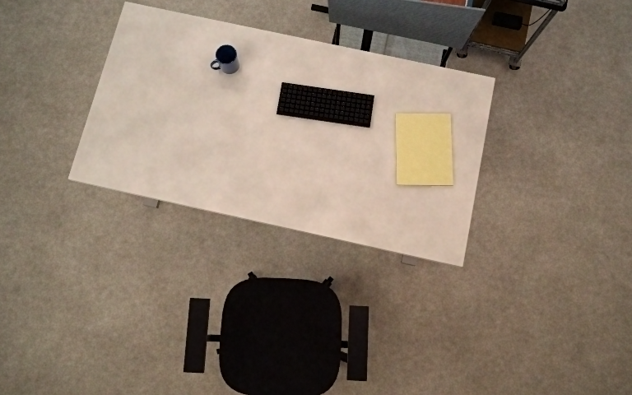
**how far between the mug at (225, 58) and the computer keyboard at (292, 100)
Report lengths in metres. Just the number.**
0.32

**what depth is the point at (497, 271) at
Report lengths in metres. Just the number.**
2.79

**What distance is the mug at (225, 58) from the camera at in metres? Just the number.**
2.23

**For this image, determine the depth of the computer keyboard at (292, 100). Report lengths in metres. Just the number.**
2.18

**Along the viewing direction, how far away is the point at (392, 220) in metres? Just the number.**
2.11

